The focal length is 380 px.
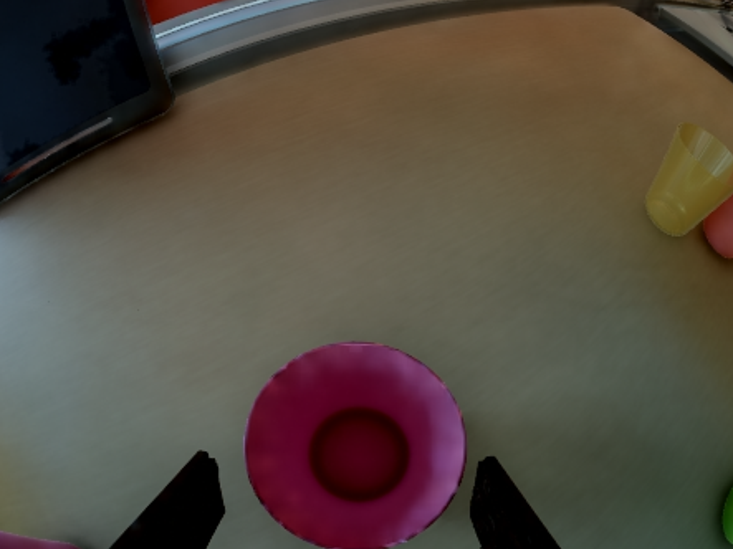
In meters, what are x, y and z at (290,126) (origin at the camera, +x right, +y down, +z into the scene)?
(-0.071, -0.136, 0.323)

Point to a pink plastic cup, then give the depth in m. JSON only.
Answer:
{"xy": [368, 439], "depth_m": 0.191}

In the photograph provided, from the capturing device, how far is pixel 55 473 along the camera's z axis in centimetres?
16.5

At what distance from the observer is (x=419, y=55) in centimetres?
39.6

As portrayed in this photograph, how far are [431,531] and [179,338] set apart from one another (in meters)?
0.188

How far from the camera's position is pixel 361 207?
0.273 metres

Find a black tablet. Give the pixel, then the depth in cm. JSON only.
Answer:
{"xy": [5, 71], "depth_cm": 20.9}

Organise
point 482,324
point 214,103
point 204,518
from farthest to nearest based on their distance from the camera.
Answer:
point 214,103 > point 482,324 > point 204,518

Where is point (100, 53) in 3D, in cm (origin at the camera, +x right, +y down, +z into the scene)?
(-26.8, -21.1, 26.0)

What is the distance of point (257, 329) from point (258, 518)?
114 mm

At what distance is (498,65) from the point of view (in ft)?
1.280

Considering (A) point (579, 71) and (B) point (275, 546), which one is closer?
(B) point (275, 546)

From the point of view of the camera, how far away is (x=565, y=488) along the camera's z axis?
6.80 inches

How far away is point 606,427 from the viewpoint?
18.8 centimetres

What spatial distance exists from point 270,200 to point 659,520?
360 mm

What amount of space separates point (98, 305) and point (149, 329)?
0.055 metres

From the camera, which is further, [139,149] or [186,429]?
[139,149]

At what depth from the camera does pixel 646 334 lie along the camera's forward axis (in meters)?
0.217

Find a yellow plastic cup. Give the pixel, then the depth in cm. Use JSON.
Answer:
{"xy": [702, 186], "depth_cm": 19.8}

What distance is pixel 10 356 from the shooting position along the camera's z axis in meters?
0.201
